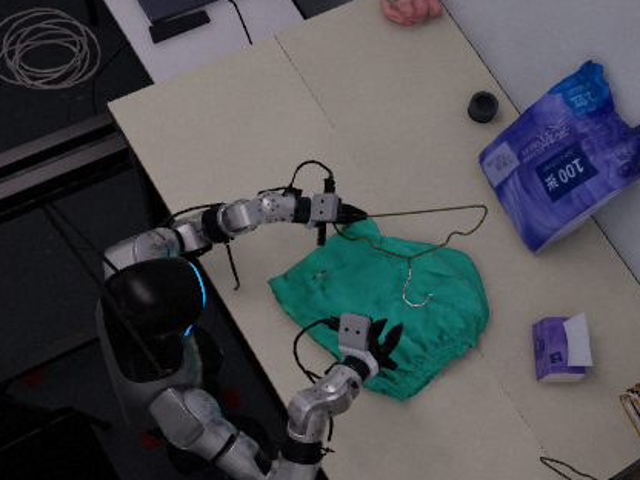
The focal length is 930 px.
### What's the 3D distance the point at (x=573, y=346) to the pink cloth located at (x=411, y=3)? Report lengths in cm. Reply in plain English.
Best guess: 86 cm.

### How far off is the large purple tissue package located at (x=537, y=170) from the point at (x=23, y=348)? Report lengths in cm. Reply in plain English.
150 cm or so.

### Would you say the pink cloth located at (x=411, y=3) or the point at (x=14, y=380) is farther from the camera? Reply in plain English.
The point at (x=14, y=380) lies farther out.

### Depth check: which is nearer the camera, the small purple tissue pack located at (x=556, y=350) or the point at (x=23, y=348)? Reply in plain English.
The small purple tissue pack located at (x=556, y=350) is nearer.

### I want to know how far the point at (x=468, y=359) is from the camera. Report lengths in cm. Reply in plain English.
Approximately 185 cm.

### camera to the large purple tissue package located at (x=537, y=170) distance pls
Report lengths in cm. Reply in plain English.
About 186 cm.

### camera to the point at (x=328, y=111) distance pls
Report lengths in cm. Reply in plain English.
Roughly 205 cm.

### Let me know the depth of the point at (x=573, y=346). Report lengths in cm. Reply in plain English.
It's roughly 180 cm from the lens.

